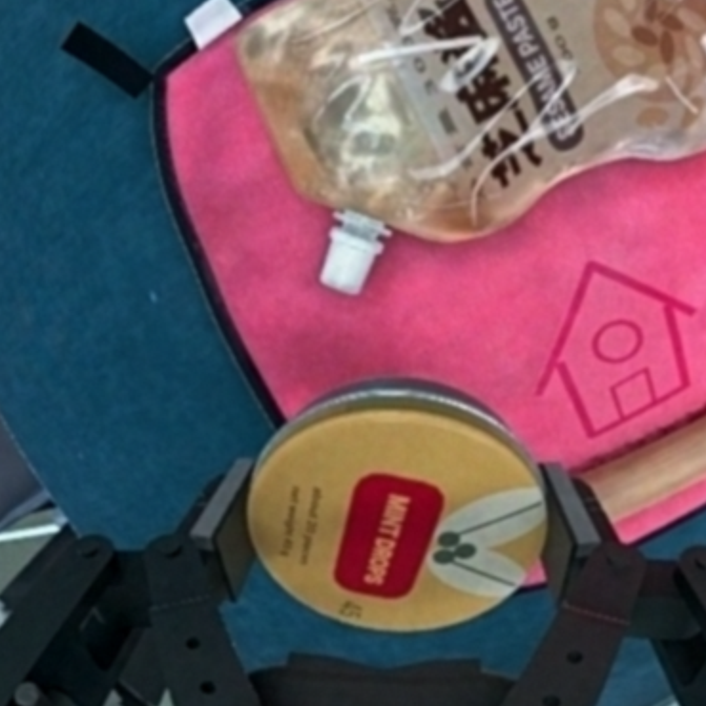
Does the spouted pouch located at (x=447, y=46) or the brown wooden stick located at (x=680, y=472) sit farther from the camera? brown wooden stick
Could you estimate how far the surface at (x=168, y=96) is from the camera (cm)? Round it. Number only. 15
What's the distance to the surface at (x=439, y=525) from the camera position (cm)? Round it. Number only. 11
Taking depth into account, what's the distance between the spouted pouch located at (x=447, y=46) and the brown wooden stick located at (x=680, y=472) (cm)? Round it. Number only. 18
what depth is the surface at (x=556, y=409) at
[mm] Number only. 172
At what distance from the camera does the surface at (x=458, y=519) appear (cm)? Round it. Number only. 10
